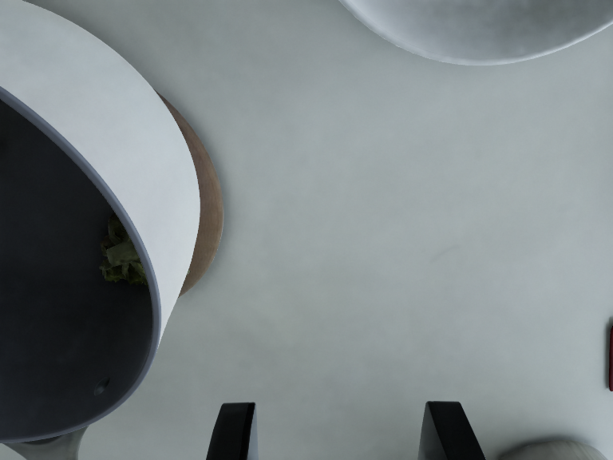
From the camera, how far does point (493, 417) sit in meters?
0.398

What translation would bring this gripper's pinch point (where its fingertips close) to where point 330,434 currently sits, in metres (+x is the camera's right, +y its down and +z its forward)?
(0.015, 0.146, 0.312)

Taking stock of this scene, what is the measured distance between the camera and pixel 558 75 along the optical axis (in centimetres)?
24.5

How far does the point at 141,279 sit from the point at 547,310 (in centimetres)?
29.3

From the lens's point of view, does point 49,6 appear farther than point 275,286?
No

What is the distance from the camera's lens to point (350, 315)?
1.100ft

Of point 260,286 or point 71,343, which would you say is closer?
point 71,343

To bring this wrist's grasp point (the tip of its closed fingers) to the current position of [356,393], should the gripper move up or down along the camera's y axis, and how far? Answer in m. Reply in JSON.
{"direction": "down", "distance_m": 0.097}

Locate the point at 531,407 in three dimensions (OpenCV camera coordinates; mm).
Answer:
(200, 158, 391)

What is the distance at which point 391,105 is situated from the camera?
0.253m

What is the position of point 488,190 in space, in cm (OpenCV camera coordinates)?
(11.7, -2.5, 28.1)

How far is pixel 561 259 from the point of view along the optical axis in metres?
0.309

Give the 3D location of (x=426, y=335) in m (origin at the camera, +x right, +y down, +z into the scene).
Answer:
(0.095, 0.083, 0.346)

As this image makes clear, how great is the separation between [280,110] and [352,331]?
180mm

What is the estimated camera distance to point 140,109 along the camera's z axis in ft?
0.626

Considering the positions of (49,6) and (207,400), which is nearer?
(49,6)

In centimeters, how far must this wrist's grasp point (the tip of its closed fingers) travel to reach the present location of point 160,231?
11.1

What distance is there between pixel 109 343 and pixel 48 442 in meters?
0.057

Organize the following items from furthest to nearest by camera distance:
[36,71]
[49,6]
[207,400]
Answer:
[207,400] → [49,6] → [36,71]

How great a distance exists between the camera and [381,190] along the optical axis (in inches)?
11.07

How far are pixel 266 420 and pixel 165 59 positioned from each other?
31.4 centimetres

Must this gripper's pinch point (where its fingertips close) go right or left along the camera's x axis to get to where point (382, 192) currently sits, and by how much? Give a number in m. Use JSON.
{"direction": "right", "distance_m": 0.042}

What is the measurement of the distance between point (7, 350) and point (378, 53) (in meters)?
0.277

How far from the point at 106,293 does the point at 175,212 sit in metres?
0.137

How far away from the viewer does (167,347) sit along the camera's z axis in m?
0.354

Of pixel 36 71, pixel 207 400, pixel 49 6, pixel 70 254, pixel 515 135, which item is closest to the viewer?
pixel 36 71

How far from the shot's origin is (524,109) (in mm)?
254
